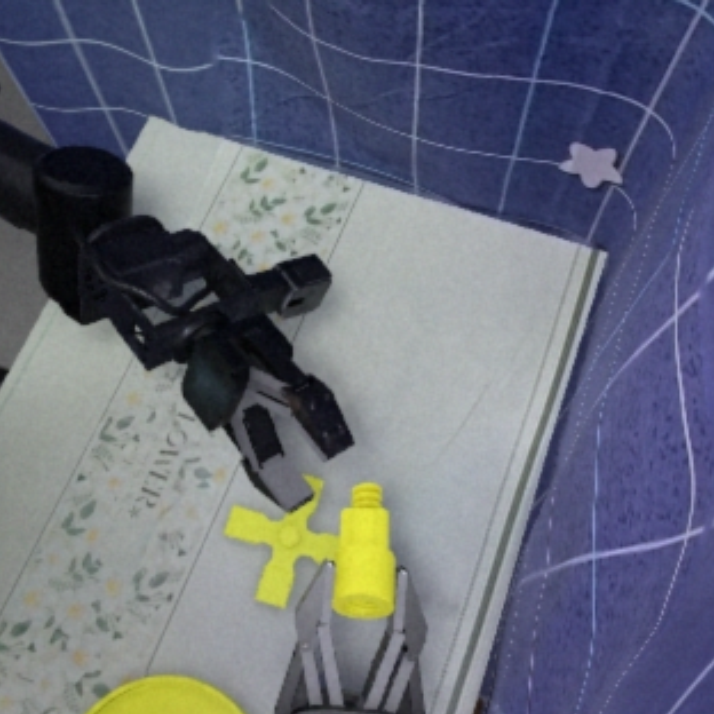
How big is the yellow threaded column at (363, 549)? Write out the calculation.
Physical span ≈ 9.1 cm
Opposite edges: (363, 483), (363, 617)
Span in pixels = 617 − 483 = 134 px
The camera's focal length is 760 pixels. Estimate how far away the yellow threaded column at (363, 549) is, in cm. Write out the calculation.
Distance = focal length × physical span / span in pixels = 760 × 9.1 / 134 = 51.6 cm
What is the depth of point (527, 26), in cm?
62.6
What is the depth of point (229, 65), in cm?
85.2
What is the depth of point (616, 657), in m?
0.372
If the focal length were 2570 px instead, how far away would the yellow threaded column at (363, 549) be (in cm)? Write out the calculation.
Distance = focal length × physical span / span in pixels = 2570 × 9.1 / 134 = 174.5 cm
